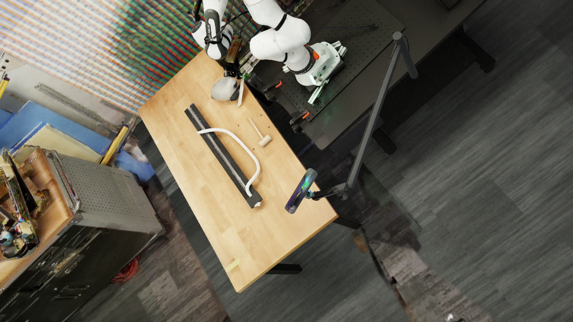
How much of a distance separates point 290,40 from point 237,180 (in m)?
0.75

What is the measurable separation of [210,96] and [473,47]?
1.48 metres

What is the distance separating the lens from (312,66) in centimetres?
207.6

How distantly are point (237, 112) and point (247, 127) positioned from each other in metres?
0.10

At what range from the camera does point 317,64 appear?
2093 millimetres

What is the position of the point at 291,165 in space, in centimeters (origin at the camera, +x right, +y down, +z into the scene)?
(2.2, 2.0, 223.9)

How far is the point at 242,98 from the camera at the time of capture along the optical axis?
243.1 centimetres

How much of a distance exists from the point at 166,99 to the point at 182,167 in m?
0.42

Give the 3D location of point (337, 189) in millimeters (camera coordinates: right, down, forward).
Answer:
(187, 104, 1731)

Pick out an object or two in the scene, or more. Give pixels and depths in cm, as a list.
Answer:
- long black slab [228,163]: 232.4 cm
- white rope [258,166]: 227.9 cm
- rounded shell [229,87]: 235.5 cm

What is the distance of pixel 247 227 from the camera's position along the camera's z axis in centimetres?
226.1

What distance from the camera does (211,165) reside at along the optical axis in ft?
7.94

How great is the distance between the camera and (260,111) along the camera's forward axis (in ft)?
7.78

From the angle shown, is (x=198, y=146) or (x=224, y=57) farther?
(x=198, y=146)

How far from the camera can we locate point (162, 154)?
2.56 meters

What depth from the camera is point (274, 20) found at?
1.80m

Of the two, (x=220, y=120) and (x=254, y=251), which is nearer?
(x=254, y=251)

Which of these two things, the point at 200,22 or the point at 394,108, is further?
the point at 394,108
